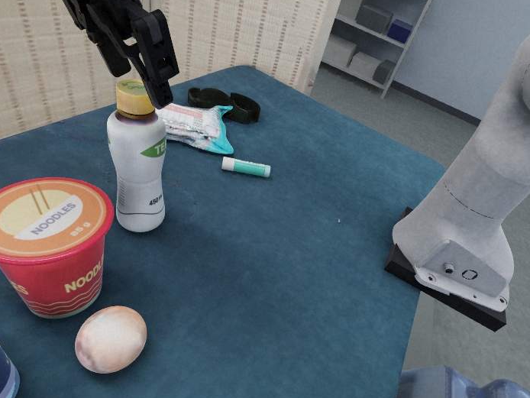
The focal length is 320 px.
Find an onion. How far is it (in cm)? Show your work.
Position in the image: (124, 339)
Opposite edges: (89, 317), (132, 361)
Apparent size = √((132 − 89)² + (361 − 317)²) = 62 px
Physical size ≈ 6.1 cm
Distance from the camera = focal length × physical size / apparent size = 320 × 6.1 / 62 = 31.5 cm
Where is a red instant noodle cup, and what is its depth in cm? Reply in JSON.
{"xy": [7, 231], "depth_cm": 28.3}
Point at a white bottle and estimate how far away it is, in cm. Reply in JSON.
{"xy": [134, 168], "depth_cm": 39.0}
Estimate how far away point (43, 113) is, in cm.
82.4
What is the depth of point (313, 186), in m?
0.68
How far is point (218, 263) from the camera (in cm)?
47.2
